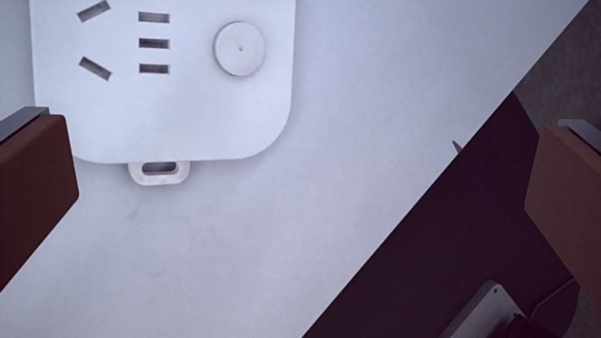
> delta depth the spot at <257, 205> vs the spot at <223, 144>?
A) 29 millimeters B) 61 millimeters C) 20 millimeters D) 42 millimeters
D
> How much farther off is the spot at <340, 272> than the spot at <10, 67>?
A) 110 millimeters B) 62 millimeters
B
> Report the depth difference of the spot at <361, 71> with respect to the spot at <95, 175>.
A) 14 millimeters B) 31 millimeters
B
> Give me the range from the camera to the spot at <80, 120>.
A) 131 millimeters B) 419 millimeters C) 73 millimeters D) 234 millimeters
A
